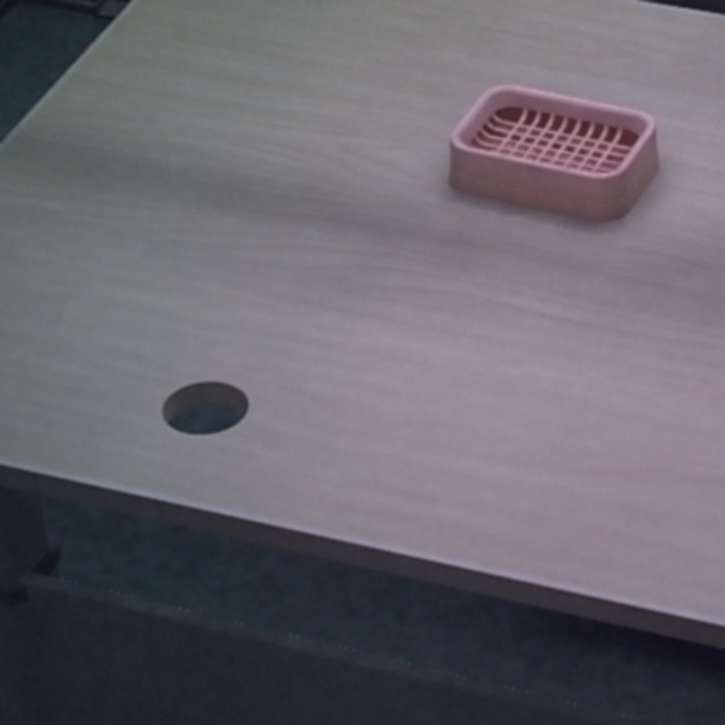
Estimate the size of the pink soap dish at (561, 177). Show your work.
True size ≈ 13.2 cm
Opposite edges: (451, 132), (655, 174)
Size in pixels = √((655 - 451)² + (174 - 132)²) = 208 px
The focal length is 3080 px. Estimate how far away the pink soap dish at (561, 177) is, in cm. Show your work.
Depth = focal length · true size / size in pixels = 3080 · 13.2 / 208 = 195.5 cm
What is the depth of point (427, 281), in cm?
187.6
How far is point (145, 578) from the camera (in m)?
2.605
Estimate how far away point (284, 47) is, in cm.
209.7
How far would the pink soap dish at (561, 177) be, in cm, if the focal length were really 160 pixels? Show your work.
Depth = focal length · true size / size in pixels = 160 · 13.2 / 208 = 10.2 cm
